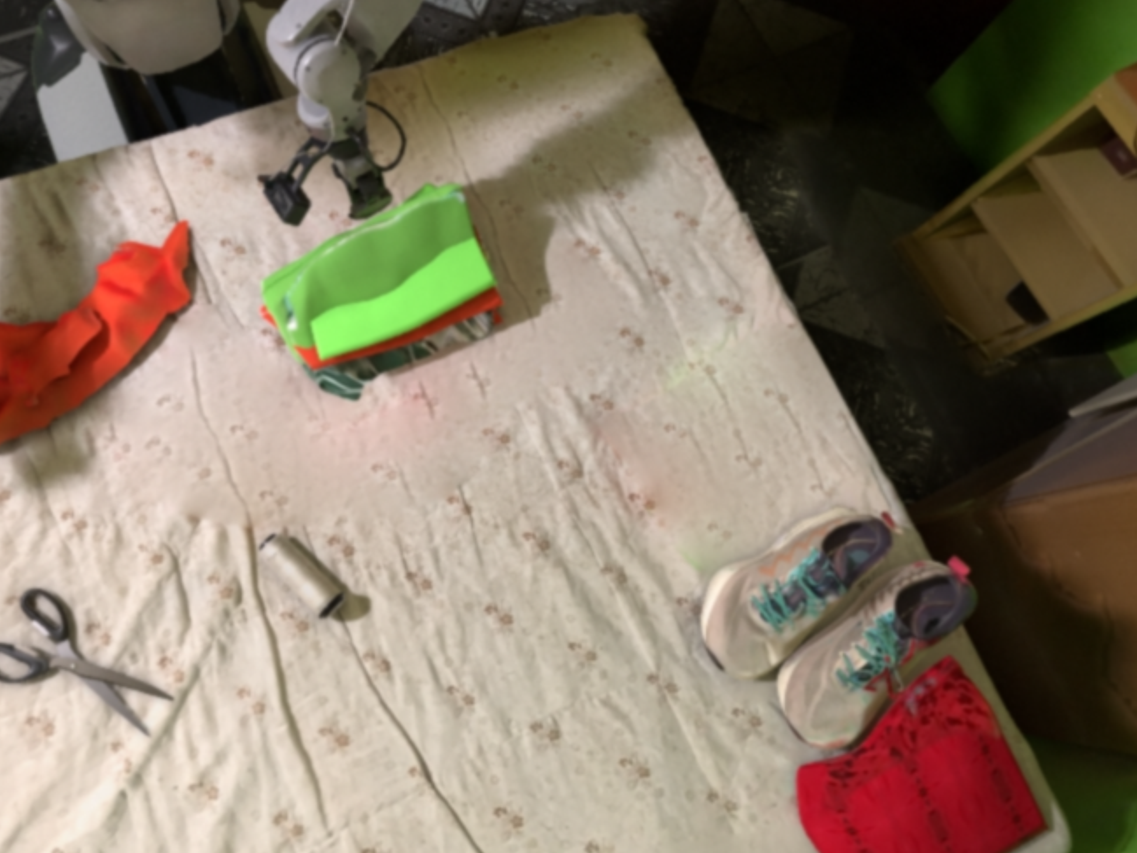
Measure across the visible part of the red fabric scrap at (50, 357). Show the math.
True size ≈ 13.5 cm
Edges: (15, 385), (99, 320)
Size in the image = √((99 - 15)² + (385 - 320)²) = 106 px
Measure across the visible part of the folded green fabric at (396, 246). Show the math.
True size ≈ 30.0 cm
Edges: (276, 327), (465, 201)
Size in the image = √((465 - 276)² + (327 - 201)²) = 227 px
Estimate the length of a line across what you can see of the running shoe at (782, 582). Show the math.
True size ≈ 27.7 cm
Edges: (709, 656), (854, 511)
Size in the image = √((854 - 709)² + (656 - 511)²) = 205 px
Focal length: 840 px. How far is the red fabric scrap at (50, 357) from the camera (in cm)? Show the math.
Distance = focal length · true size / size in the image = 840 · 13.5 / 106 = 107.0 cm
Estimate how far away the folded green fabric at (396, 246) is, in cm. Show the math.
Distance = focal length · true size / size in the image = 840 · 30.0 / 227 = 111.0 cm
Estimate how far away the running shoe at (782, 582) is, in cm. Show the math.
Distance = focal length · true size / size in the image = 840 · 27.7 / 205 = 113.5 cm
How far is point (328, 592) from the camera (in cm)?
103.8
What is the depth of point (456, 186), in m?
1.12
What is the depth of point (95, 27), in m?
1.14
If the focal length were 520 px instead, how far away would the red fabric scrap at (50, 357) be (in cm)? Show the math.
Distance = focal length · true size / size in the image = 520 · 13.5 / 106 = 66.2 cm
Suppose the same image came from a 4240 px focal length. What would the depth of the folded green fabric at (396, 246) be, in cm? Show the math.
Distance = focal length · true size / size in the image = 4240 · 30.0 / 227 = 560.4 cm
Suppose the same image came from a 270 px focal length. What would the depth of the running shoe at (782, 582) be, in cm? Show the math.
Distance = focal length · true size / size in the image = 270 · 27.7 / 205 = 36.5 cm
